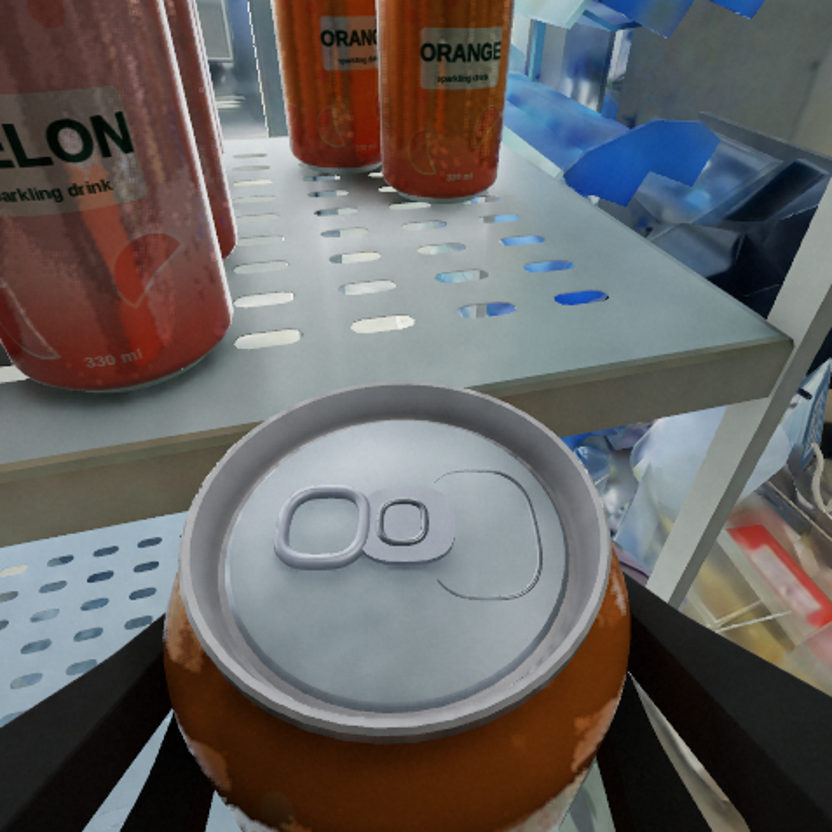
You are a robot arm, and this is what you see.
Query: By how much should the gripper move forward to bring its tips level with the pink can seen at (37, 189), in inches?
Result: About 1.7in along the axis.
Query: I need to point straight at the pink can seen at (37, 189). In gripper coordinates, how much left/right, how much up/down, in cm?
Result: You'd move 7.8cm to the left and 7.1cm up.
